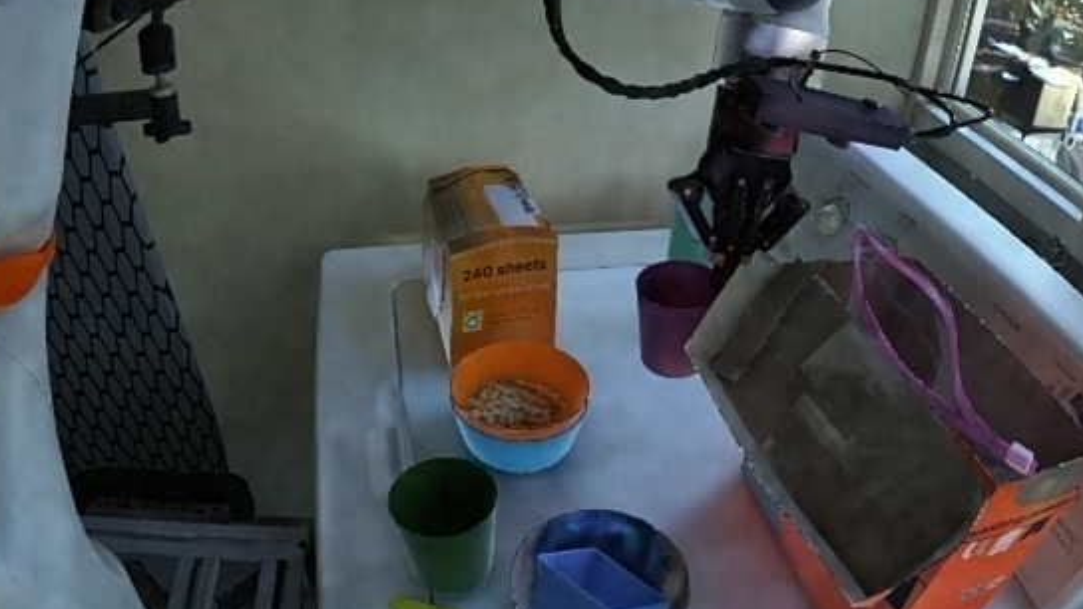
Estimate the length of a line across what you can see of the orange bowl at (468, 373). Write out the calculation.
Real span ≈ 11.9 cm
Edges: (450, 390), (589, 390)
Span in pixels = 589 − 450 = 139 px
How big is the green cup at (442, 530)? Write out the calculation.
Real span ≈ 10.0 cm
Edges: (442, 458), (442, 593)
Span in pixels = 593 − 458 = 135 px
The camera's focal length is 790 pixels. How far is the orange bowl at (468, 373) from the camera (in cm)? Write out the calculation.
Depth = focal length × real span ÷ span in pixels = 790 × 11.9 ÷ 139 = 67.6 cm
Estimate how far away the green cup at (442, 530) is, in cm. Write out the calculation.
Depth = focal length × real span ÷ span in pixels = 790 × 10.0 ÷ 135 = 58.5 cm
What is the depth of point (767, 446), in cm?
50.0
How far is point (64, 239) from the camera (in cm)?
85.2
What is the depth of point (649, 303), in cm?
63.3
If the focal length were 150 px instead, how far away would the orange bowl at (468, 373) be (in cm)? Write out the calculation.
Depth = focal length × real span ÷ span in pixels = 150 × 11.9 ÷ 139 = 12.8 cm
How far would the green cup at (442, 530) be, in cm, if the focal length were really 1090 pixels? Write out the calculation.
Depth = focal length × real span ÷ span in pixels = 1090 × 10.0 ÷ 135 = 80.7 cm
